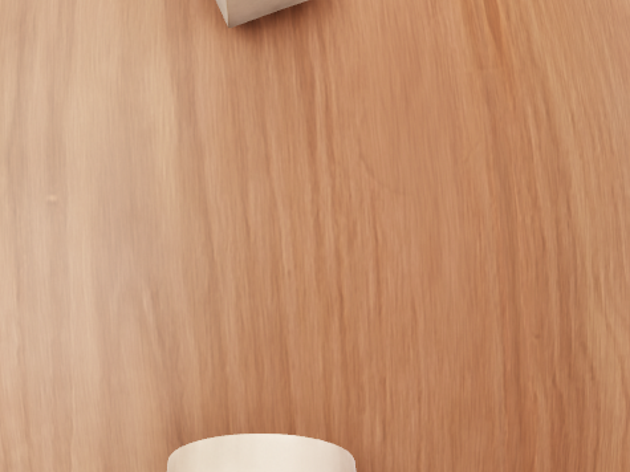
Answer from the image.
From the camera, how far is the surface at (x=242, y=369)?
173 millimetres
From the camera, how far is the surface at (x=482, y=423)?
179 millimetres
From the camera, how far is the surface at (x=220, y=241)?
175 millimetres
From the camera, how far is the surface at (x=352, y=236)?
178 millimetres
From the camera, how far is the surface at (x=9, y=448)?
165 millimetres
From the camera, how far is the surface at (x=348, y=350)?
176 millimetres
